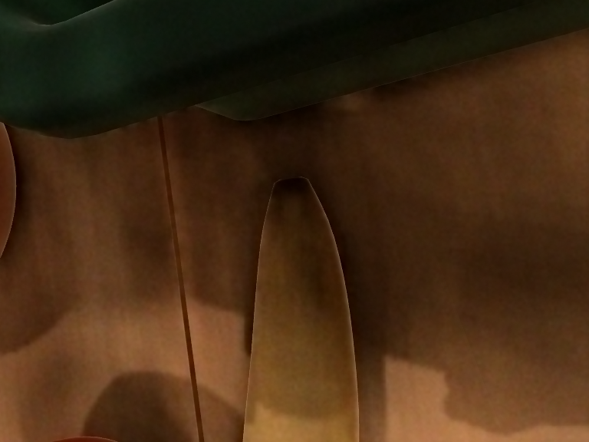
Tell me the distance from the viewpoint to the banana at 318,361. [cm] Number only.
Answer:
9.5
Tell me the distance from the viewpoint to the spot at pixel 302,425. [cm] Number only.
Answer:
9.4
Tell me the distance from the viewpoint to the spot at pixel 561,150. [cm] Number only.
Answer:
10.2
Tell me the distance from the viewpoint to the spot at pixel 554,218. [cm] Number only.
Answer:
10.2
